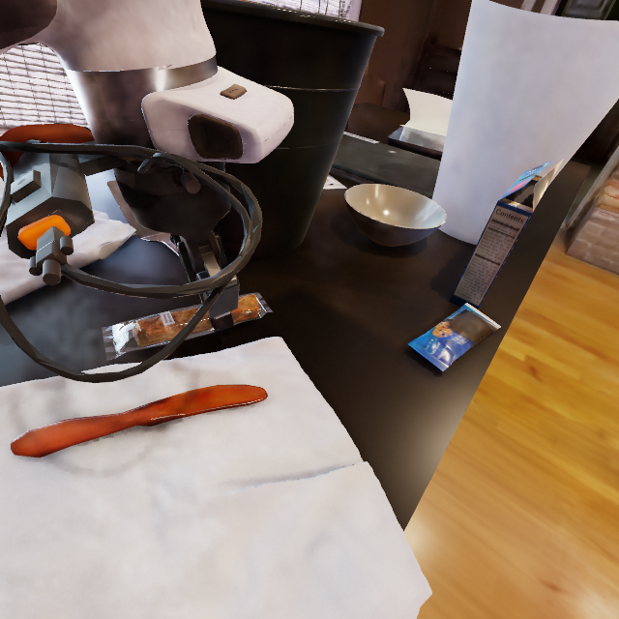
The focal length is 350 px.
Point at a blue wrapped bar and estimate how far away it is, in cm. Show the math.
Pixel: (450, 345)
Opposite edges: (443, 320), (466, 350)
Apparent span = sqrt((466 - 443)^2 + (350 - 320)^2) = 38 px
Real span ≈ 4.4 cm
Distance from the camera = focal length * real span / apparent span = 350 * 4.4 / 38 = 40.5 cm
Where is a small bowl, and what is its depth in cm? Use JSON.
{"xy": [388, 217], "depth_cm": 63.3}
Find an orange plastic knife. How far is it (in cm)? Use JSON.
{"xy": [222, 398], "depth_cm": 28.9}
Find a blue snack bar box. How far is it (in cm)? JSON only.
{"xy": [521, 195], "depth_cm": 44.6}
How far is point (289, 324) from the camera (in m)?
0.404
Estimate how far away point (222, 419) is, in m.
0.279
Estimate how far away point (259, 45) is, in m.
0.307
